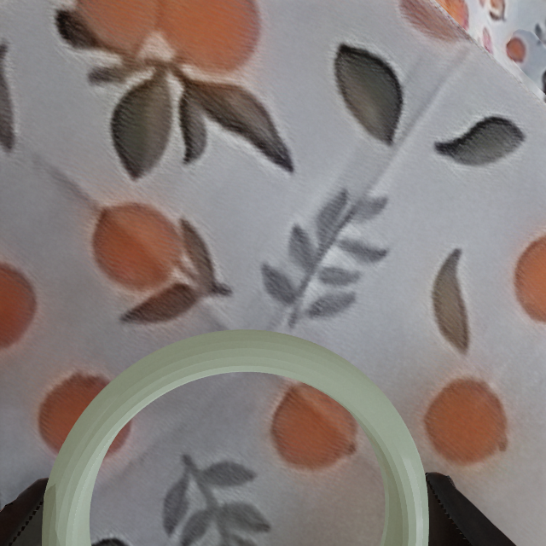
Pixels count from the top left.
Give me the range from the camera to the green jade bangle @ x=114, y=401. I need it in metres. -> 0.081 m
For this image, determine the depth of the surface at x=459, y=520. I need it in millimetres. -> 76 mm
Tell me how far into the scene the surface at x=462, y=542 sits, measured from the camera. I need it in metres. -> 0.073 m
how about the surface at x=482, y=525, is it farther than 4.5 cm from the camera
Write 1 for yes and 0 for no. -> 1
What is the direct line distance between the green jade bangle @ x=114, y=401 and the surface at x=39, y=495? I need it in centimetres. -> 2.2 cm
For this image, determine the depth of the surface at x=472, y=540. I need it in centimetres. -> 7.2 cm
